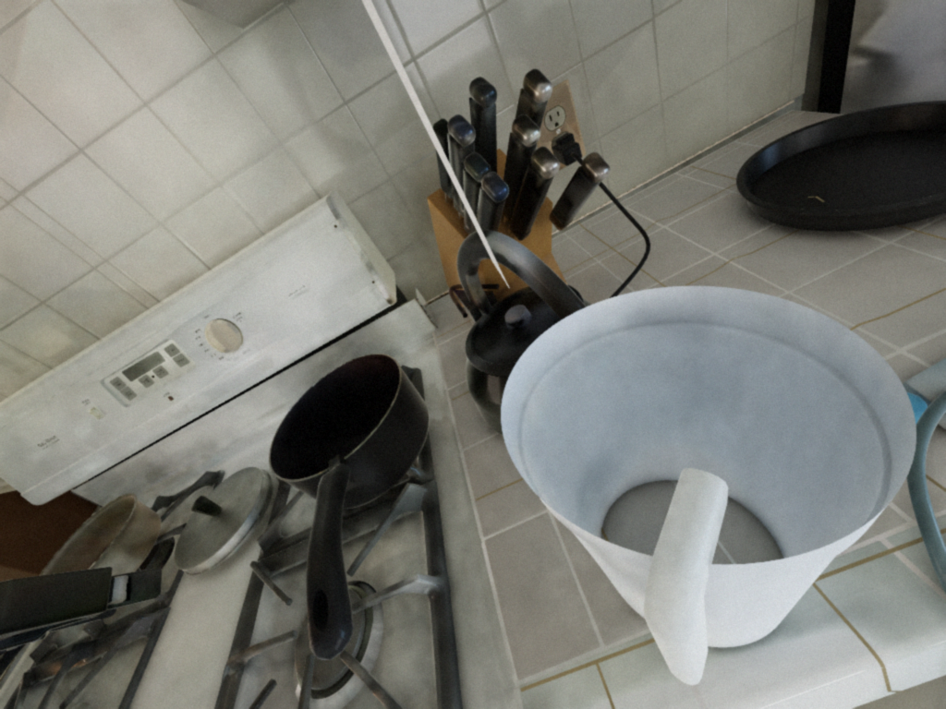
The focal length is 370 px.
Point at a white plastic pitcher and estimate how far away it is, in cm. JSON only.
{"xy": [767, 361], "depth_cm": 18.4}
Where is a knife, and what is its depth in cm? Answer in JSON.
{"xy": [539, 85], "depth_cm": 29.0}
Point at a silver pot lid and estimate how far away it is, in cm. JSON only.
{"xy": [215, 531], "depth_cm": 51.7}
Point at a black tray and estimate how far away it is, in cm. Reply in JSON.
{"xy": [876, 162], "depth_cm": 46.7}
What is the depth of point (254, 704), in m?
0.326
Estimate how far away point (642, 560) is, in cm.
12.4
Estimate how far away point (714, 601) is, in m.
0.150
